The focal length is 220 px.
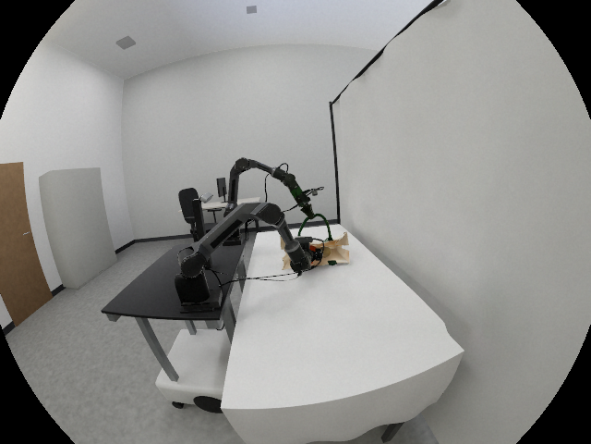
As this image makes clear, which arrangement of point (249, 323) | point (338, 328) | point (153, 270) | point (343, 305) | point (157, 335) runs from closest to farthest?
point (338, 328) < point (249, 323) < point (343, 305) < point (153, 270) < point (157, 335)

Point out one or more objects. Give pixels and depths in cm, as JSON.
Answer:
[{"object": "cream bag", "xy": [334, 258], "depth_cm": 103.2}]

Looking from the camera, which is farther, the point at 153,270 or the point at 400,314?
the point at 153,270

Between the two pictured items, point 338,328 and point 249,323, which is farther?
point 249,323

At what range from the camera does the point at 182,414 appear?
75.0 centimetres

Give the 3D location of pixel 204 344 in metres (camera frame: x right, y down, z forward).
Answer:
(-0.556, 0.748, 1.088)

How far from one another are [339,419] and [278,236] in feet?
4.10

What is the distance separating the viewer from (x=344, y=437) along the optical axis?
1.200 ft

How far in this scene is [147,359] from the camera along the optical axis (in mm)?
1127

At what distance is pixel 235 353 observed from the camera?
1.595ft

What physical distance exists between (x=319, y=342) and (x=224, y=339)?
893mm

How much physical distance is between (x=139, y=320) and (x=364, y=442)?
117.5 cm

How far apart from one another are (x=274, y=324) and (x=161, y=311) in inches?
14.33

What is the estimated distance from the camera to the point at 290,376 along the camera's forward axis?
0.41 metres

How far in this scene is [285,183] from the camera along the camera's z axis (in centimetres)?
108.1

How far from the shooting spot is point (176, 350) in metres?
1.01

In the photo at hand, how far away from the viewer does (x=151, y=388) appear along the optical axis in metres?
0.89

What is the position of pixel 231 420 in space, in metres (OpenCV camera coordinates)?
(-0.145, 0.449, 0.325)
